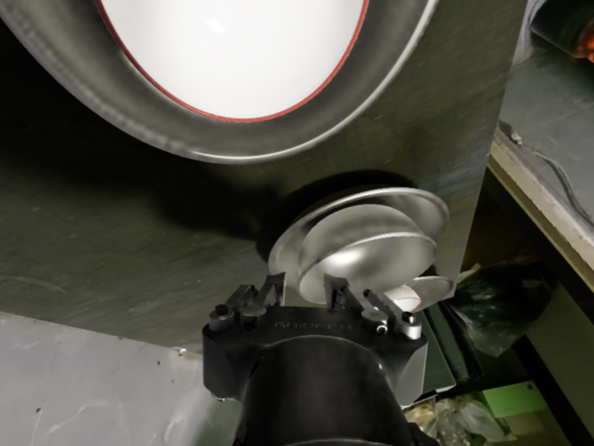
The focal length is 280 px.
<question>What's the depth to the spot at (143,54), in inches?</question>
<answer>Approximately 4.1 in</answer>
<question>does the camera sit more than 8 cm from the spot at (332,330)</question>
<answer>Yep</answer>
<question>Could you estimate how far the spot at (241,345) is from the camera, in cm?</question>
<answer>Approximately 10.4 cm</answer>
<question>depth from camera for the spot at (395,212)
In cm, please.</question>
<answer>Approximately 23.0 cm</answer>
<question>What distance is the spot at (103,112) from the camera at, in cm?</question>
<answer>Approximately 12.6 cm</answer>
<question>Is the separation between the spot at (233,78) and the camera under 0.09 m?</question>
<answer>Nope</answer>
